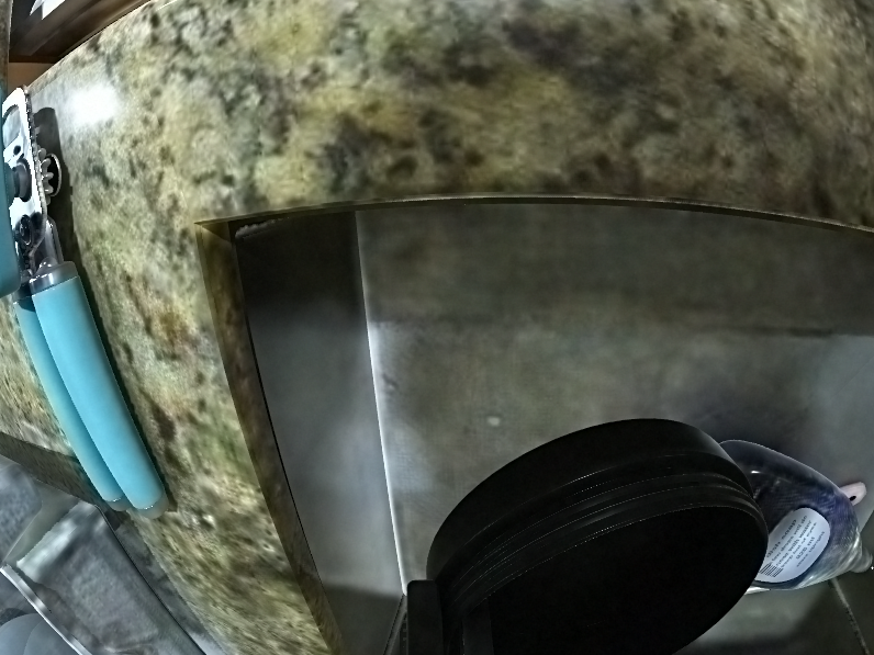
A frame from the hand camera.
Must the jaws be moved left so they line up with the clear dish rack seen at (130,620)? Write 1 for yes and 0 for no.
1
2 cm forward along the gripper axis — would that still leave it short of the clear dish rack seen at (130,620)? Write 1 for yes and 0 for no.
1
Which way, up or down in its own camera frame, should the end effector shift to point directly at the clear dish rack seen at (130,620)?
down
